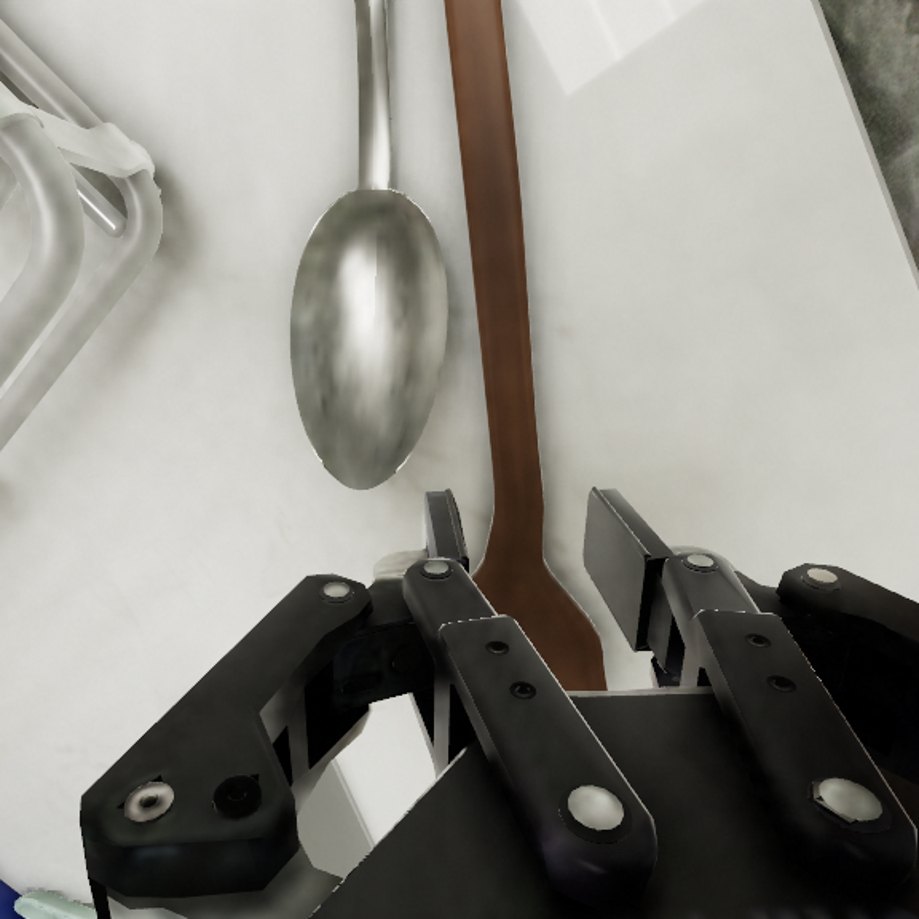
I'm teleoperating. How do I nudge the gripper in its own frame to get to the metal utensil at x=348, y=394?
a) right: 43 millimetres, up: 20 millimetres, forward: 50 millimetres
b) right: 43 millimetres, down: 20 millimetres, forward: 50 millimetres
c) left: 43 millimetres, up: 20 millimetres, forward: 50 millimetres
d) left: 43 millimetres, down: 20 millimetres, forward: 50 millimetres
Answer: c) left: 43 millimetres, up: 20 millimetres, forward: 50 millimetres
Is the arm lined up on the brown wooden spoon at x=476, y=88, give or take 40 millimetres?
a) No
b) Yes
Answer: a) No
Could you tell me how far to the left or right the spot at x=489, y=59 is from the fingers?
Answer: left: 5 millimetres
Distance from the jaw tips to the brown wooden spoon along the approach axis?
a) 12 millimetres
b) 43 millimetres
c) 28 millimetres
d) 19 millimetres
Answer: b) 43 millimetres
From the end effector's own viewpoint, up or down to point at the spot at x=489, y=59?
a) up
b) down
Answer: a) up
